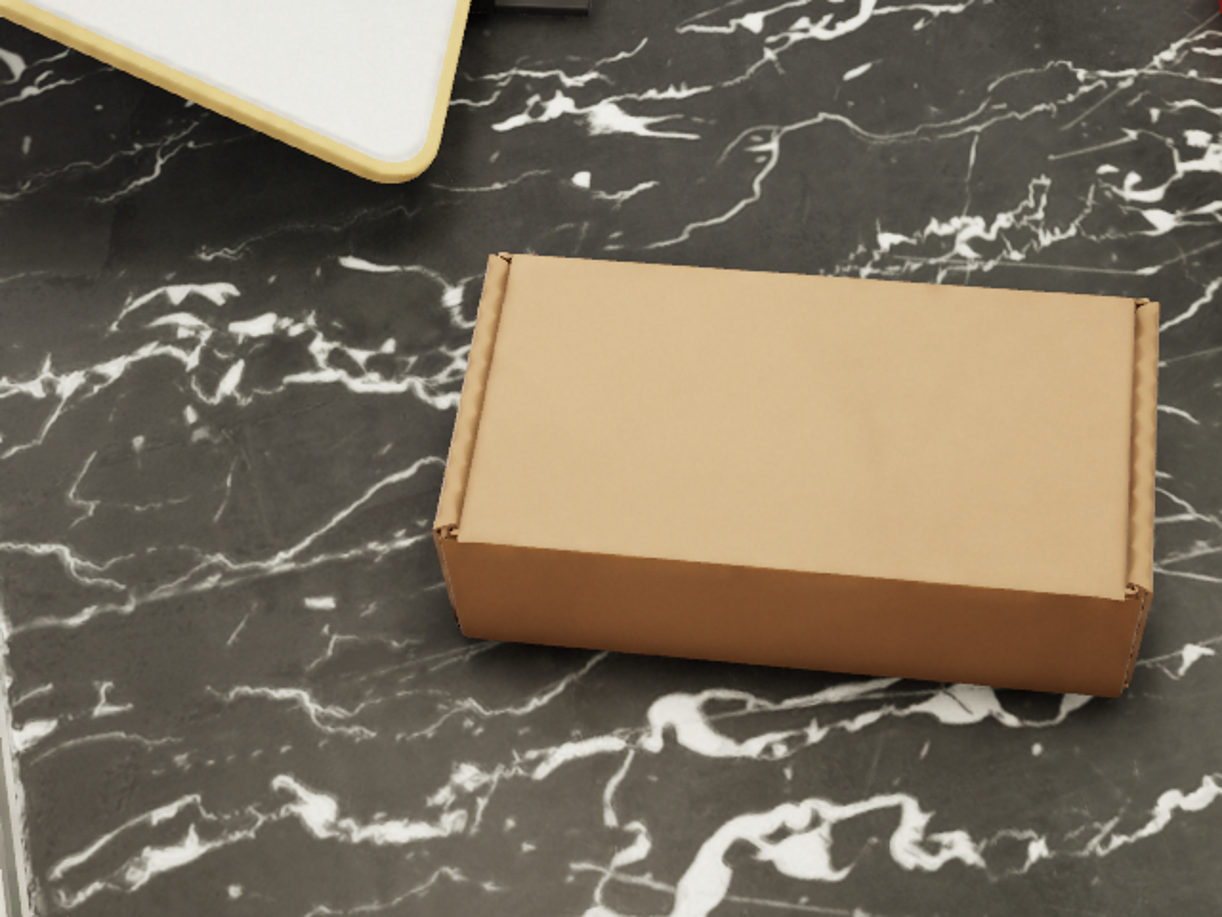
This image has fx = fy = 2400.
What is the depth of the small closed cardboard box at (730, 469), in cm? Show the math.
Physical size: about 18.5 cm
Edges: (448, 449), (1155, 499)
Size in the image = sqrt((1155 - 448)^2 + (499 - 449)^2) = 709 px
Depth = focal length * physical size / size in the image = 2400 * 18.5 / 709 = 62.6 cm
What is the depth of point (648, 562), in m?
0.62
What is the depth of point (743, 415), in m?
0.64
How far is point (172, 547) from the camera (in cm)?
69.1
